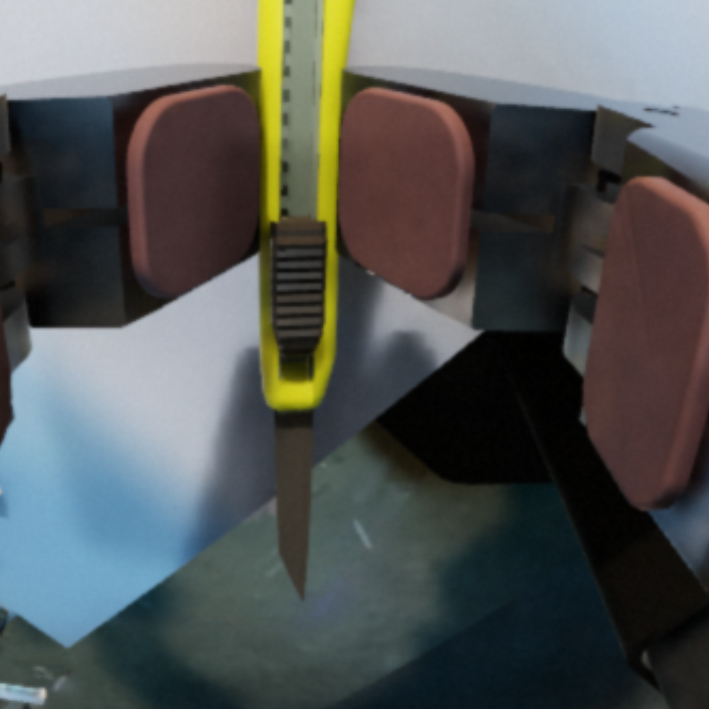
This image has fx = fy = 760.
In the depth comparison of the point at 441,139 and the yellow utility knife located at 297,30, the closer one is the point at 441,139.
Comparing the point at 265,141 with the point at 646,256, the nearer to the camera is the point at 646,256.
In this image, the depth of the point at 141,441 is roughly 20.7 cm.
